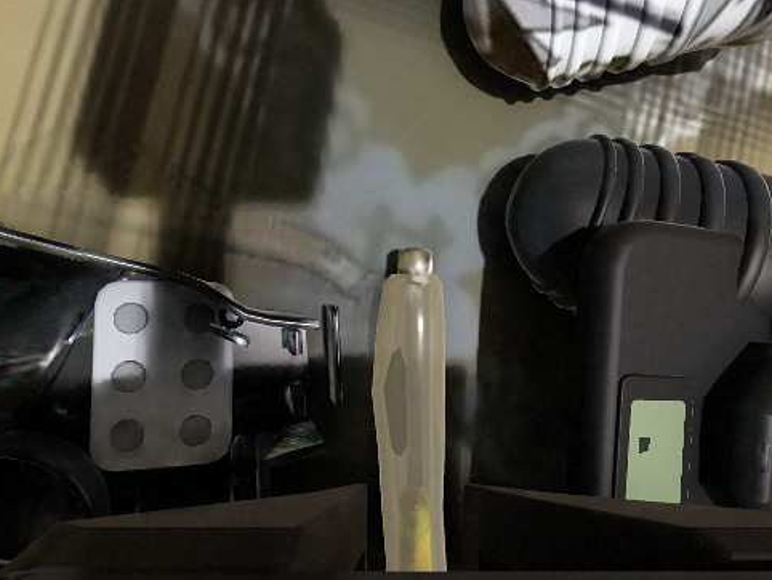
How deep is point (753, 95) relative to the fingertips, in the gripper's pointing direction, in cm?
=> About 3.7 cm, forward only.
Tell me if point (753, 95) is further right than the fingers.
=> yes
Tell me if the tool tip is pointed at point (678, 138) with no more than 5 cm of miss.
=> no
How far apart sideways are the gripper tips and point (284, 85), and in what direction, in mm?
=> 27 mm left, more or less.
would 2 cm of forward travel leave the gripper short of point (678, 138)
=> yes
